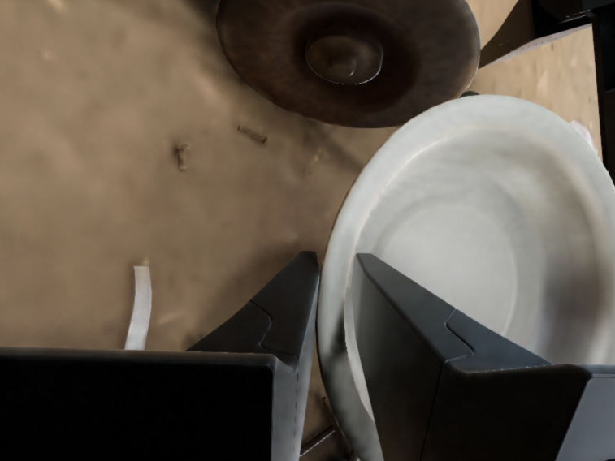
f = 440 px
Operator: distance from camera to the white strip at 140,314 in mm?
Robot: 177 millimeters.
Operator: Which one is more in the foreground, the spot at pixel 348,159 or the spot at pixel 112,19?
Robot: The spot at pixel 112,19.
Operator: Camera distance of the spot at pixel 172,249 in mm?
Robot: 186 millimeters.
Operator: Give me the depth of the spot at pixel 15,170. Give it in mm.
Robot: 151 millimeters.
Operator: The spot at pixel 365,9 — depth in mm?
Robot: 144 millimeters.
